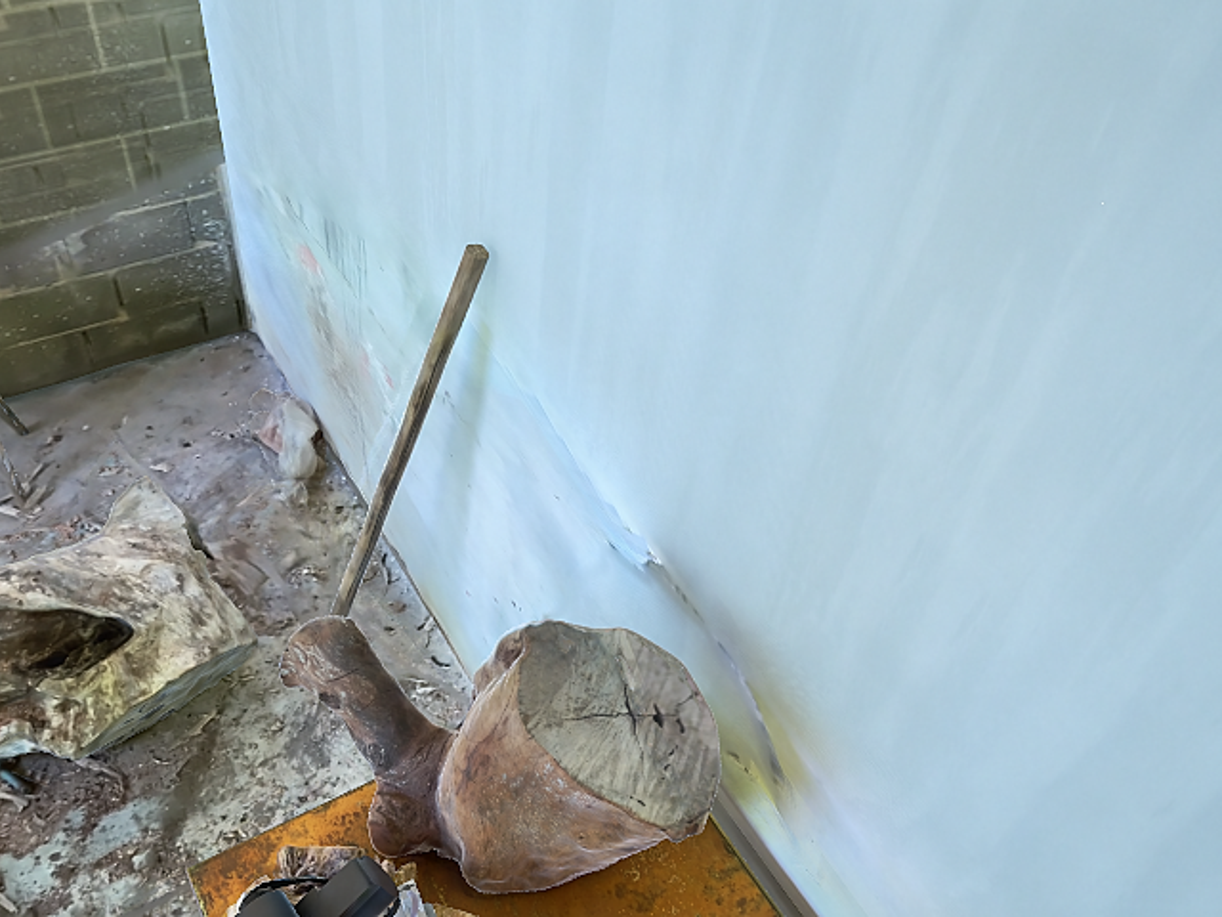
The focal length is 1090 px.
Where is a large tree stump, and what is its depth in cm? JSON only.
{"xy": [514, 776], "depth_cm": 144.2}
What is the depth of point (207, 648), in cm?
257.9
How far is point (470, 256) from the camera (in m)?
1.872
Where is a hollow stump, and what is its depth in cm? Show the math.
Position in the image: (102, 629)
Opposite edges: (48, 552), (142, 729)
Span in pixels = sqrt((142 - 48)^2 + (729 - 552)^2) = 200 px
True span: about 48.7 cm
Distance = focal length * true span / span in pixels = 1090 * 48.7 / 200 = 265.4 cm
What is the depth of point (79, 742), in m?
2.525
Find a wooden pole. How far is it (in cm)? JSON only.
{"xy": [455, 312], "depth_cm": 195.8}
